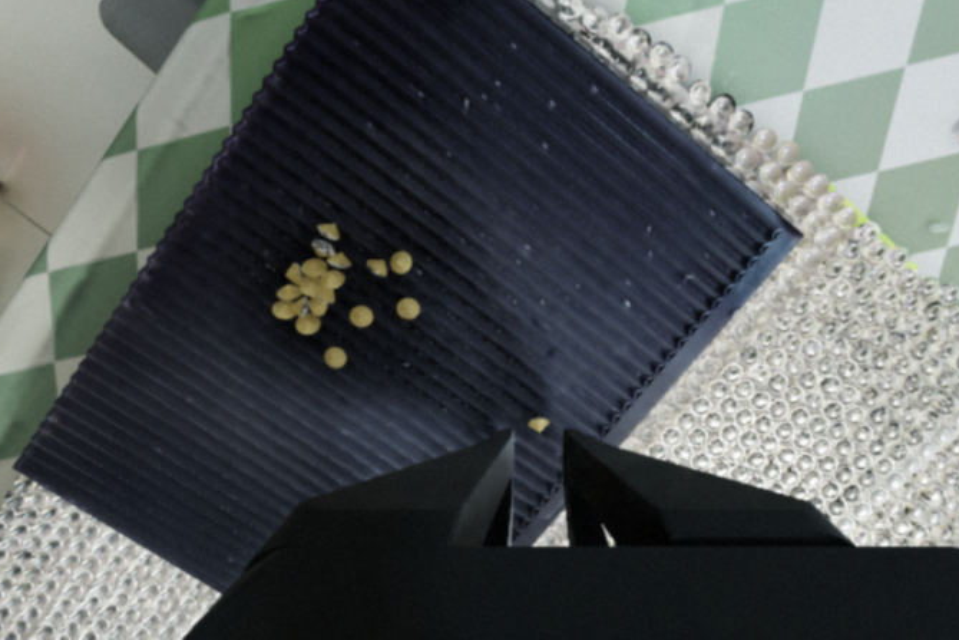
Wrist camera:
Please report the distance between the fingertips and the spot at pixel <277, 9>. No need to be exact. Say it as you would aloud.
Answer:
sixteen centimetres
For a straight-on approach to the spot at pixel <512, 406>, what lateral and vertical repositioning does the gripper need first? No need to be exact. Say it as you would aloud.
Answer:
left: one centimetre / up: one centimetre
